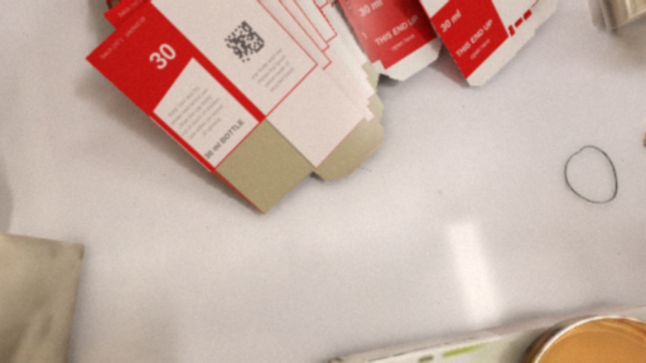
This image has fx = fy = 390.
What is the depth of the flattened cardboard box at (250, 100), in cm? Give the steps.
Physical size ~ 17.5 cm
Opposite edges: (144, 4), (335, 178)
Apparent size = sqrt((335 - 144)**2 + (178 - 4)**2) = 258 px
Distance from the camera = focal length * physical size / apparent size = 390 * 17.5 / 258 = 26.5 cm
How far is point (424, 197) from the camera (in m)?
0.30
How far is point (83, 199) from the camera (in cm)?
27.6
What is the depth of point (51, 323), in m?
0.23
